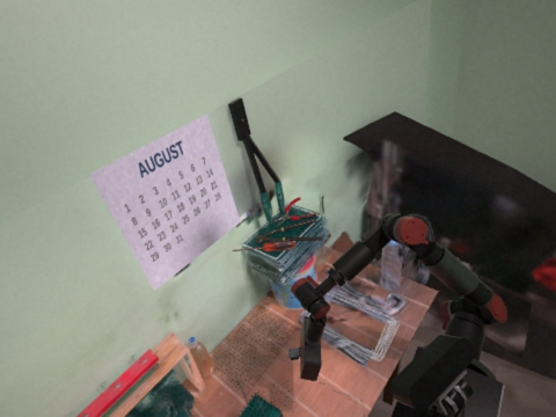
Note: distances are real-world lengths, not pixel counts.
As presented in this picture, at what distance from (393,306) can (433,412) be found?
775mm

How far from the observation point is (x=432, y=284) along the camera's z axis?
67.01 inches

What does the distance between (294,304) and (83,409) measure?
773 millimetres

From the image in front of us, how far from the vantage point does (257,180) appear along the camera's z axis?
1.148 m

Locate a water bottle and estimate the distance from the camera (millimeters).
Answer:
(394, 264), 1294 millimeters

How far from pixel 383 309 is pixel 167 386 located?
815 millimetres

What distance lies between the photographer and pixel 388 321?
128.5 cm

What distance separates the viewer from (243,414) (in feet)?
3.063

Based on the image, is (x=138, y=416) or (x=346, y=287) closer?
(x=138, y=416)

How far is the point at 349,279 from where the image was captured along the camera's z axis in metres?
0.869

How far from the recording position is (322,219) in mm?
1288

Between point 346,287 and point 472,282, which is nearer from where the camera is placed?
point 472,282

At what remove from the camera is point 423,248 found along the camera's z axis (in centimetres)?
86.6

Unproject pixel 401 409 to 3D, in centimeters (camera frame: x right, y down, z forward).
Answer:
(23.9, 39.2, 69.5)

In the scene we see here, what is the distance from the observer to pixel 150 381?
95.1cm

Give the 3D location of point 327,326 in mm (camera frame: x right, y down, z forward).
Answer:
(180, 435, 1291)

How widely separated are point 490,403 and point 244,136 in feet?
2.887
